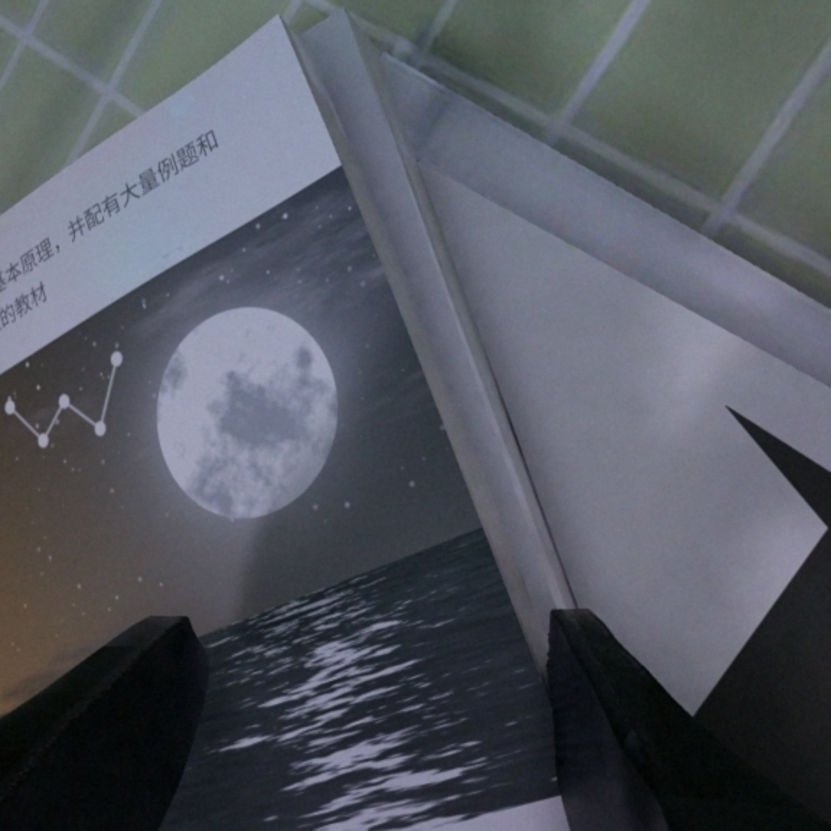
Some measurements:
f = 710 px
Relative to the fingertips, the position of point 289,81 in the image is higher.
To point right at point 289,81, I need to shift 0.02 metres left and 0.09 metres up.
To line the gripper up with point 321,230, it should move 0.01 metres left and 0.06 metres up.
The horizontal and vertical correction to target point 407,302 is 0.00 metres right and 0.05 metres up.
